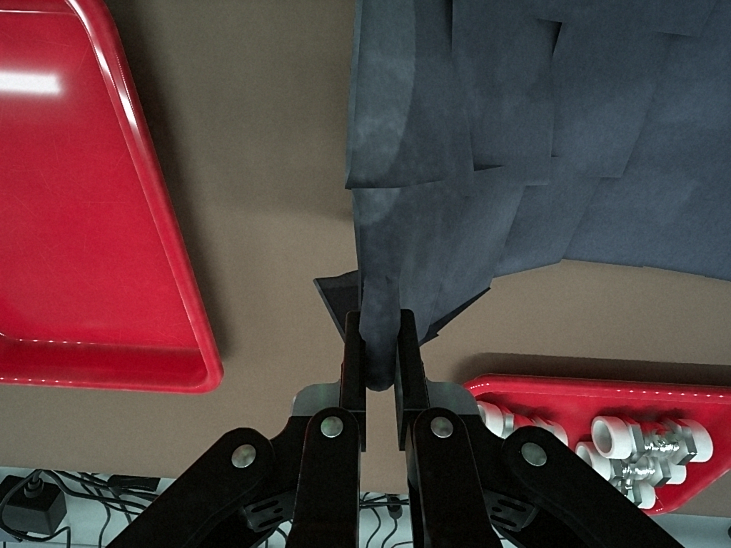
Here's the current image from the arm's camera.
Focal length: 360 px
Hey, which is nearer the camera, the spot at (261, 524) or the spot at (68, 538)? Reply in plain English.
The spot at (261, 524).
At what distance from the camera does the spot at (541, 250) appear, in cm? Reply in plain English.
Somewhere near 26 cm.
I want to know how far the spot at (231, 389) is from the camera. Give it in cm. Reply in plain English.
Somewhere near 41 cm.
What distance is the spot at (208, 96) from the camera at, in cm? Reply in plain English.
Looks like 23 cm.
